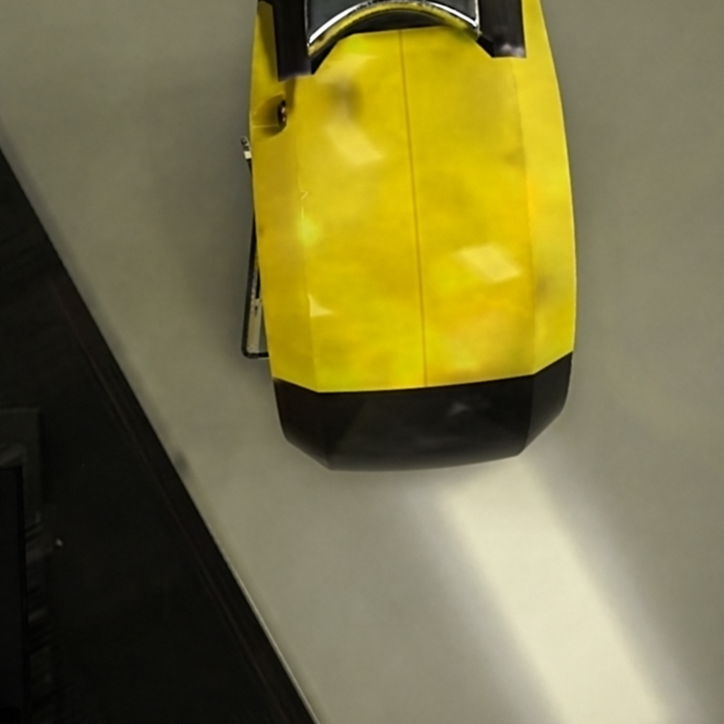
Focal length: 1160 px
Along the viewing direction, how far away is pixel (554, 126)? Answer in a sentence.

I'd say 16.1 cm.

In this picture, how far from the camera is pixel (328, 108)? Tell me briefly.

15.7 cm, roughly.

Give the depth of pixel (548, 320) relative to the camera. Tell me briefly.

Estimated at 16.1 cm.

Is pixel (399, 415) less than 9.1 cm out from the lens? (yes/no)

No.

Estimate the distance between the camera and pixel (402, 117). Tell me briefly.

Maybe 15.6 cm.

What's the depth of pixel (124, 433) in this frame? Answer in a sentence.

It's 128.9 cm away.

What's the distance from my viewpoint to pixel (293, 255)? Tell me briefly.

Depth: 15.6 cm.

